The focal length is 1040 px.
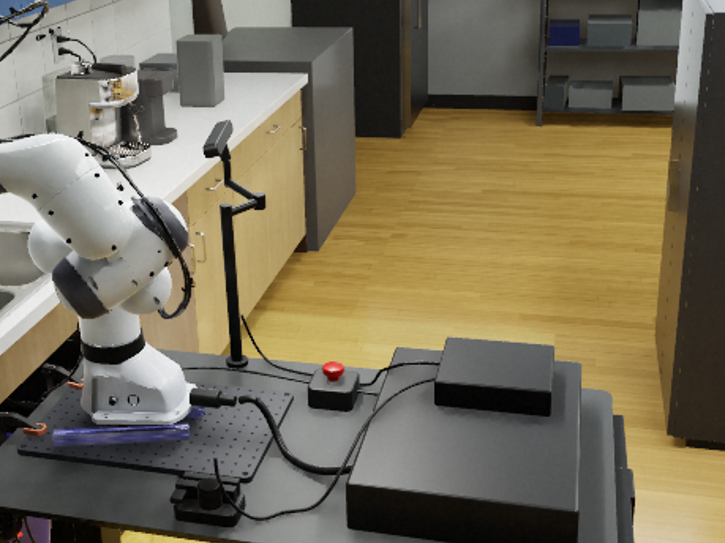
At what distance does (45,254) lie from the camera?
176.4 cm

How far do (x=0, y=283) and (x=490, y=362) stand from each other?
1486 mm

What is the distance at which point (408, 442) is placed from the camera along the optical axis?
1.774 m

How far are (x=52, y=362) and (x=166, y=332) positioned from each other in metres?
0.418

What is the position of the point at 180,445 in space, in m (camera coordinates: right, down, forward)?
(-0.333, 0.319, 1.907)

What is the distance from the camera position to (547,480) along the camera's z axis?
5.495 feet

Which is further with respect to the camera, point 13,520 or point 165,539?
point 165,539

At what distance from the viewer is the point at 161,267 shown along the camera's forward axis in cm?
153.6

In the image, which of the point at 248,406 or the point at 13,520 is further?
the point at 248,406

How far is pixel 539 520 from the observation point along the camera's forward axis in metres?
1.621

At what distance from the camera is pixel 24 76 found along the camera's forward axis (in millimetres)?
3380

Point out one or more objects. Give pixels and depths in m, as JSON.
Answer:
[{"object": "silver espresso machine", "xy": [98, 120], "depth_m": 3.290}]

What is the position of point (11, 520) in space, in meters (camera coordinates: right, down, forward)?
(-0.644, 0.458, 1.894)

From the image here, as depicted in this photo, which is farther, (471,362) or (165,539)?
(165,539)

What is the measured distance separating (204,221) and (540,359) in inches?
70.99

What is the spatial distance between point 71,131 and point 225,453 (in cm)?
173.6

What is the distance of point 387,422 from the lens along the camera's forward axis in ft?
6.018

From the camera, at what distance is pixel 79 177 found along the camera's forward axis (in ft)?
4.580
